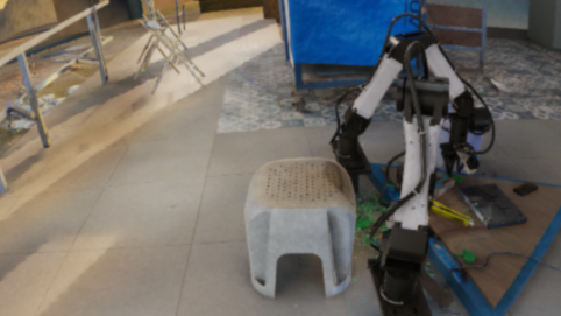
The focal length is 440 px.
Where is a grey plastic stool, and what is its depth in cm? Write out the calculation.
Position in the image: (279, 190)
Edge pixels: (245, 227), (354, 227)
Size in the image = 354 - 245 = 109 px
True size ≈ 25.1 cm
Distance = focal length * true size / size in the image = 440 * 25.1 / 109 = 101.3 cm
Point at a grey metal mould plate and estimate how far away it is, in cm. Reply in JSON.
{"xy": [491, 206], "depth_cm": 109.6}
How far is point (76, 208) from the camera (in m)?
1.54
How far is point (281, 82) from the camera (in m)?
2.48
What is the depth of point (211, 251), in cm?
122.2
